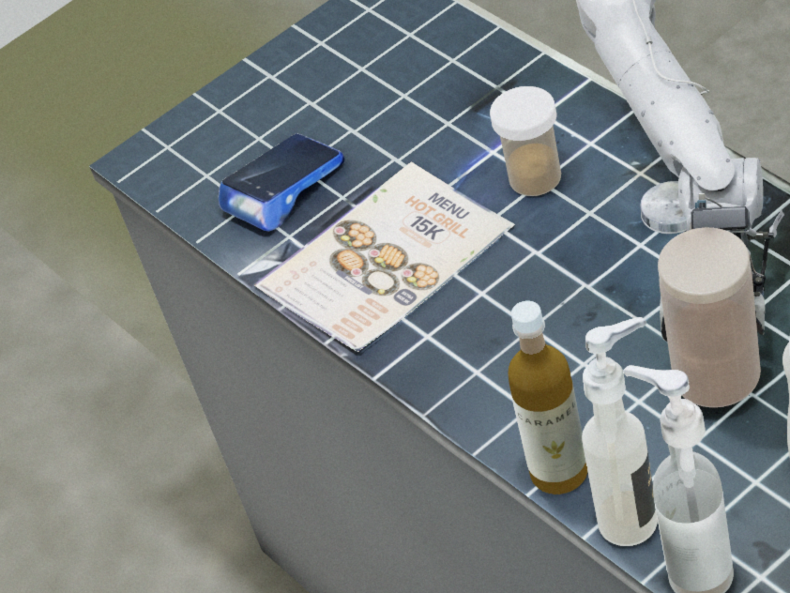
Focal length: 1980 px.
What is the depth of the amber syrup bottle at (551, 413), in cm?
237.0
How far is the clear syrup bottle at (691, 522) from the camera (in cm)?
218.4
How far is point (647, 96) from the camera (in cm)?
254.6
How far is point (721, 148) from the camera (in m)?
2.502
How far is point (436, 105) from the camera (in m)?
2.905
